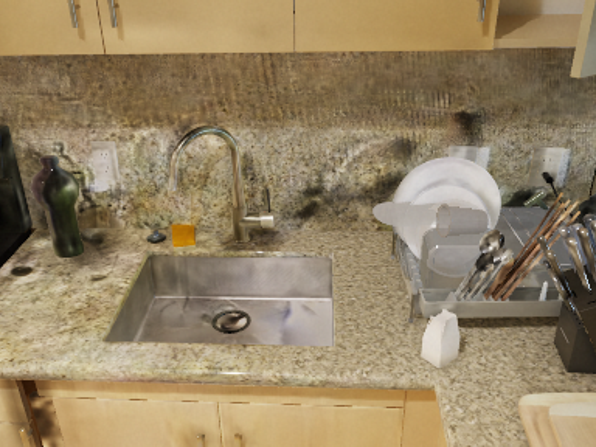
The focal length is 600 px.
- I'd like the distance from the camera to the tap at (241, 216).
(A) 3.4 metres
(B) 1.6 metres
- (B)
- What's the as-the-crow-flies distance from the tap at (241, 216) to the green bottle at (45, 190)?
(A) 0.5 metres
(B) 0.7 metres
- (A)
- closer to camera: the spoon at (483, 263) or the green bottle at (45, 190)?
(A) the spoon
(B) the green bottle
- (A)
